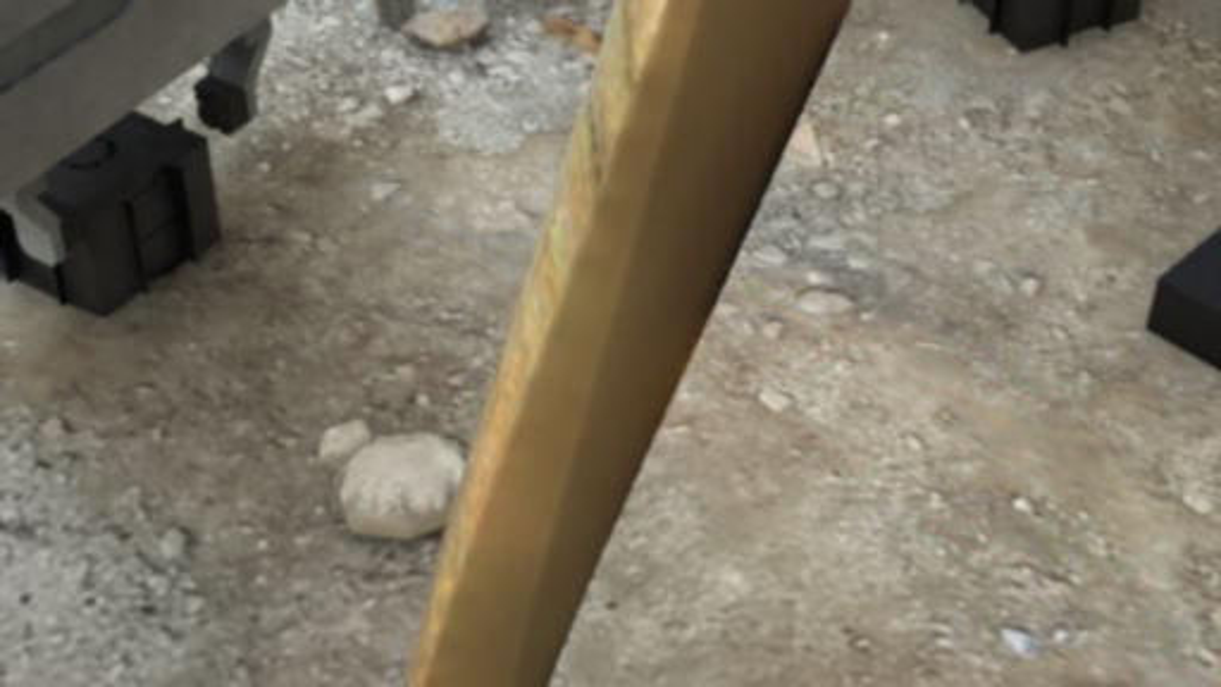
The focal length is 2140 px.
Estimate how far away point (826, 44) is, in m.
0.357
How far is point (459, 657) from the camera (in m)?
0.489
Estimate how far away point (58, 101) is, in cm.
69.5
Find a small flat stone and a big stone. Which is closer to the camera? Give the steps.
Small flat stone: at (463, 20), depth ≈ 94.2 cm
Big stone: at (380, 494), depth ≈ 69.4 cm
Comparison: 69.4 < 94.2
Closer to the camera: big stone
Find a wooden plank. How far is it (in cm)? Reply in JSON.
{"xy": [661, 230], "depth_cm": 37.1}
